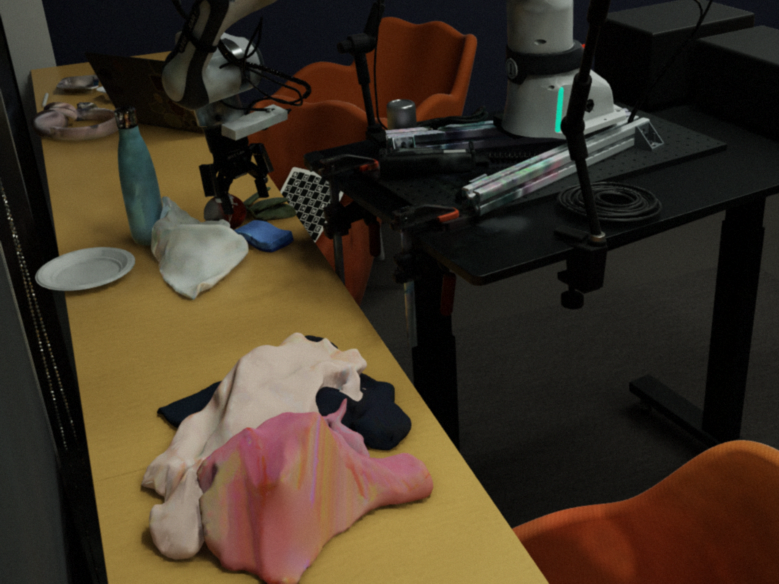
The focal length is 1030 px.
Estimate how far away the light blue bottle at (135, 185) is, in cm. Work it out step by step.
Actual size ≈ 6.7 cm
Opposite edges: (121, 188), (157, 181)
Size in pixels = √((157 - 121)² + (188 - 181)²) = 37 px
Depth = focal length · actual size / size in pixels = 1030 · 6.7 / 37 = 186.5 cm
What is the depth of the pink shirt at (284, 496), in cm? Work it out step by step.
Actual size ≈ 24.0 cm
Opposite edges: (208, 548), (364, 443)
Size in pixels = √((364 - 208)² + (548 - 443)²) = 188 px
Depth = focal length · actual size / size in pixels = 1030 · 24.0 / 188 = 131.5 cm
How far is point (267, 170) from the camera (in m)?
1.99
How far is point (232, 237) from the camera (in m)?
1.89
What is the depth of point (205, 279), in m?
1.82
